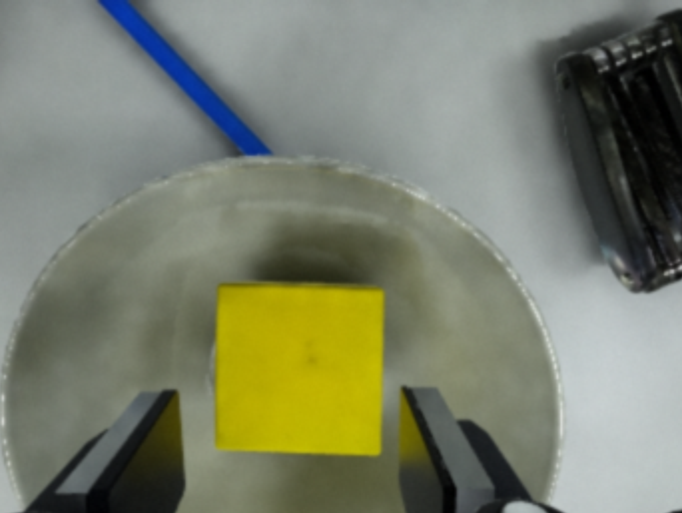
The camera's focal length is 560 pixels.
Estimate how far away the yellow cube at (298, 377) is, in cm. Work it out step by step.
Actual size ≈ 5.0 cm
Edge pixels: (297, 452), (300, 283)
Size in pixels = √((300 − 297)² + (452 − 283)²) = 169 px
Distance from the camera = focal length × actual size ÷ size in pixels = 560 × 5.0 ÷ 169 = 16.6 cm
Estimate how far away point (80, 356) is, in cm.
17.6
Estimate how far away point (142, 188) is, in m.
0.14
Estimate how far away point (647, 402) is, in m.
0.24
